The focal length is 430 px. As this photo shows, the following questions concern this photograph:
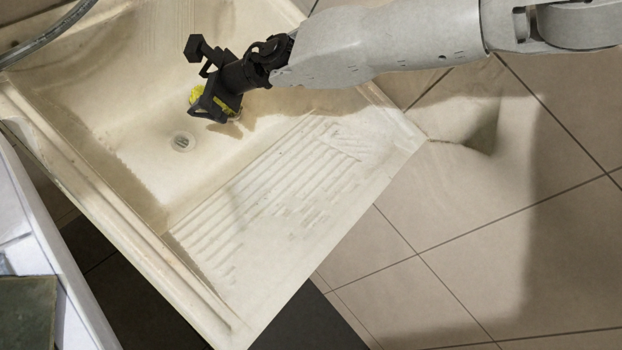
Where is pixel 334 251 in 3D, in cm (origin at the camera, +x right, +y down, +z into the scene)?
(8.2, 26.1, 145.6)

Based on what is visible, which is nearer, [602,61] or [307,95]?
[602,61]

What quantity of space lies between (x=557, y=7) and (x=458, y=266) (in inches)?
30.14

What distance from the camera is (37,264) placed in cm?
48.7

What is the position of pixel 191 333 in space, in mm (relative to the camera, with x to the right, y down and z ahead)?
(-409, 541, 1448)

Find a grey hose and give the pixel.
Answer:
(4, 62)

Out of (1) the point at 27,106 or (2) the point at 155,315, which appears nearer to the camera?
(1) the point at 27,106

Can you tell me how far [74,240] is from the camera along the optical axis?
142.6 centimetres

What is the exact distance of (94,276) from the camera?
4.611 ft

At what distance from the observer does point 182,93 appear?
104.1cm

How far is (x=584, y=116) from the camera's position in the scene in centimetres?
70.3

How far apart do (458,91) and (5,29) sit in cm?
77.6

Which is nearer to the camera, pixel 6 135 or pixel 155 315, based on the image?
pixel 6 135

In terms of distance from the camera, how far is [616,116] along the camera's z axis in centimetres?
67.1

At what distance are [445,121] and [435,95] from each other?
61mm

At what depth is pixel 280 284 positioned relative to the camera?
0.668 meters

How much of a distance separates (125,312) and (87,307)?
986 mm

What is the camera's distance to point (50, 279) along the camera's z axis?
467 mm
